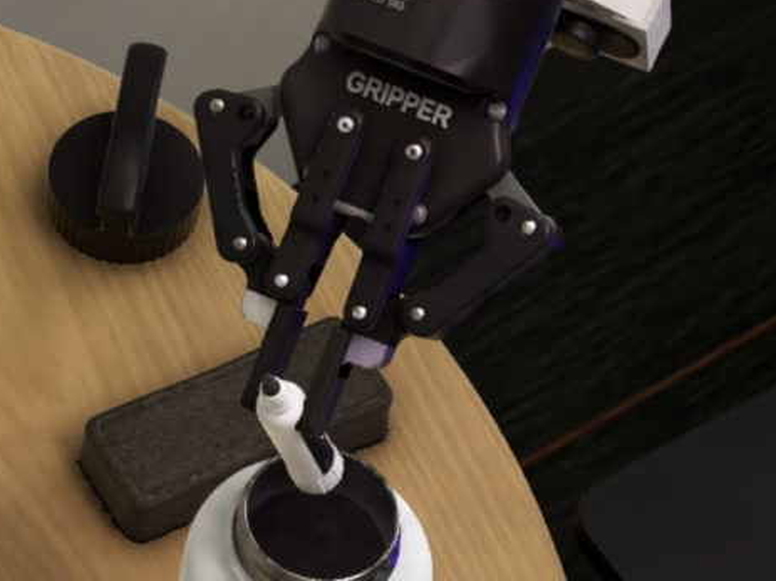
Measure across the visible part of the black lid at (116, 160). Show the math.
Actual span ≈ 6.7 cm
Edges: (45, 183), (187, 138)
Apparent span = √((187 − 45)² + (183 − 138)²) = 149 px
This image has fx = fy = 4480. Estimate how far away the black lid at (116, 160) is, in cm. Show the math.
Depth = focal length × actual span ÷ apparent span = 4480 × 6.7 ÷ 149 = 201.4 cm
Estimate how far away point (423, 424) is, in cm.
190.1
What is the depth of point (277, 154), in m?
2.77
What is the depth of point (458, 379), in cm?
191.7
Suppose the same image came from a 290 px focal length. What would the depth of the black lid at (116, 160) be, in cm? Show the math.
Depth = focal length × actual span ÷ apparent span = 290 × 6.7 ÷ 149 = 13.0 cm
